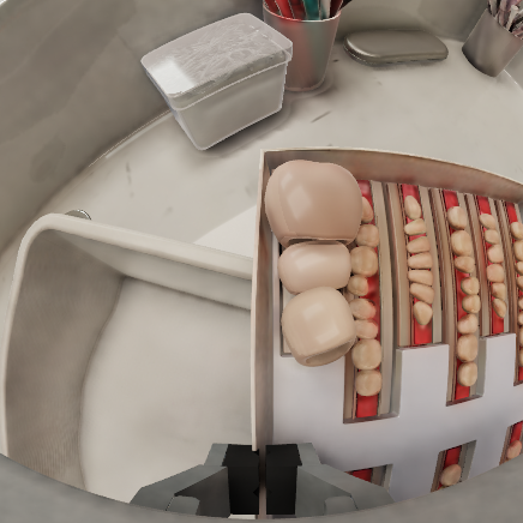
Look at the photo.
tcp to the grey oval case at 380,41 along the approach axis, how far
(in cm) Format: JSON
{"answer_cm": 10.7}

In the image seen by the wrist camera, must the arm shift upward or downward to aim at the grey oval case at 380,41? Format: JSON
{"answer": "up"}

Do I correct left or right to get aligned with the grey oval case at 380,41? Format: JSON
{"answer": "right"}

